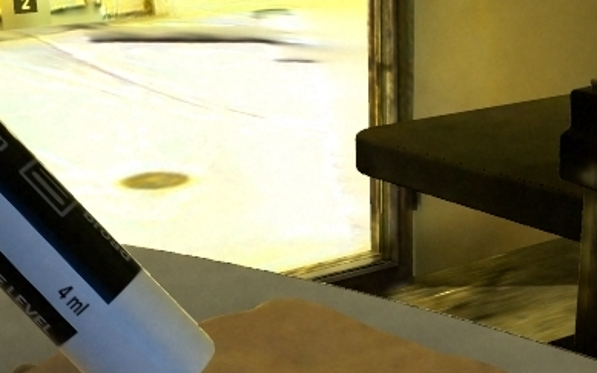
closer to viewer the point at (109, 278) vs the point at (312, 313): point at (109, 278)
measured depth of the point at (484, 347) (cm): 33
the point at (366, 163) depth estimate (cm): 54
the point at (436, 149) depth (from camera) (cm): 51
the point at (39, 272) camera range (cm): 16
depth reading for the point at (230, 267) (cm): 41
